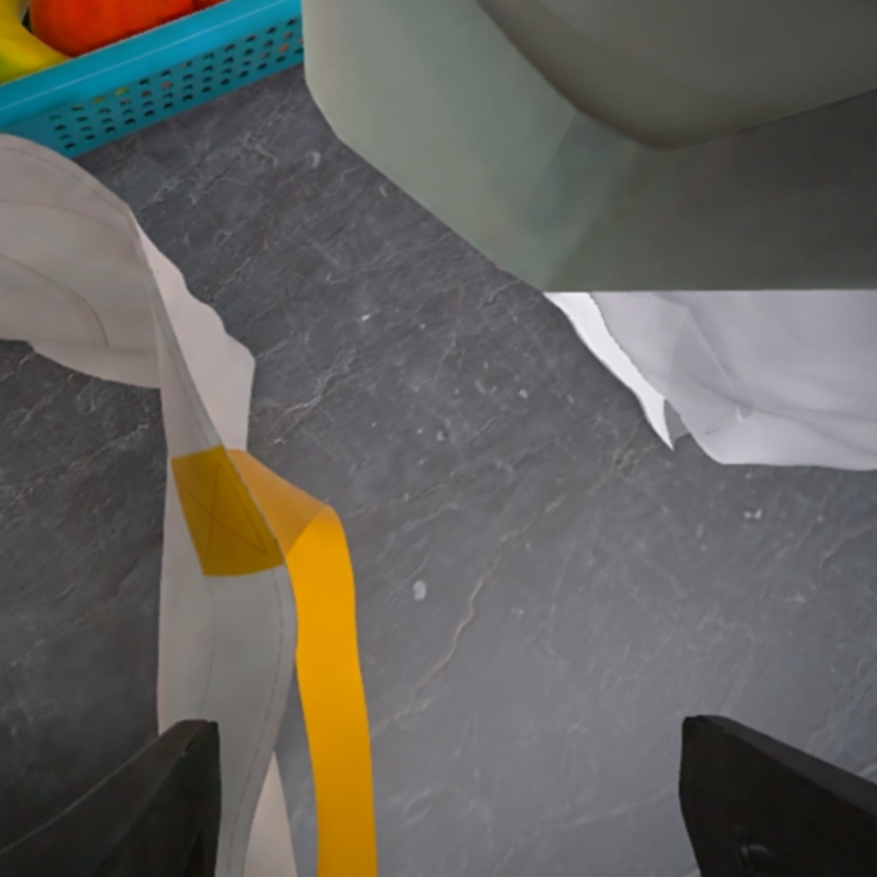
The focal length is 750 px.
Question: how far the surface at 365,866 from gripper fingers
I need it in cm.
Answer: Approx. 17.6 centimetres

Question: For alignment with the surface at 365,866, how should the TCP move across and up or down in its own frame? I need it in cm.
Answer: Left: 0.4 centimetres and down: 12.9 centimetres

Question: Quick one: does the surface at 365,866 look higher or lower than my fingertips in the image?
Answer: Lower

